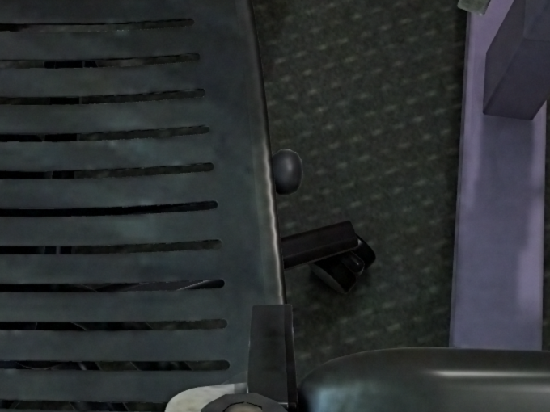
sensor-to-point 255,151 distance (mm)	591
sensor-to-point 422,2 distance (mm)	1151
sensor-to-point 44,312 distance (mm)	611
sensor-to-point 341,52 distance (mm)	1133
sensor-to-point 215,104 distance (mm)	608
